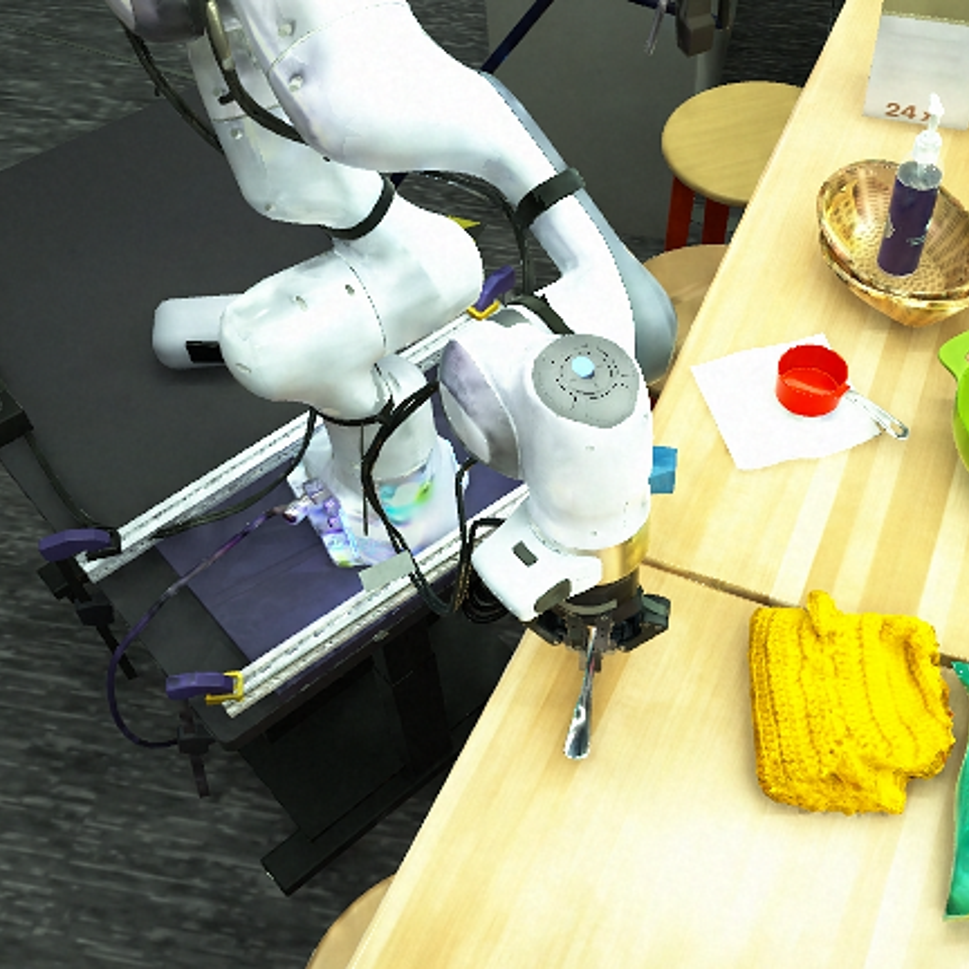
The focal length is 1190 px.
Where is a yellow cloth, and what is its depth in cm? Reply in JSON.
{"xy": [813, 680], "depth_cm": 99.7}
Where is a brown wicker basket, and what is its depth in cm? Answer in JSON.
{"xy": [947, 277], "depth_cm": 132.7}
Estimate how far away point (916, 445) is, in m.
1.213
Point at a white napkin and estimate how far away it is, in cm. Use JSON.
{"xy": [745, 402], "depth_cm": 124.4}
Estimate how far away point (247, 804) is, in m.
2.003
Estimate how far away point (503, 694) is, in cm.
104.0
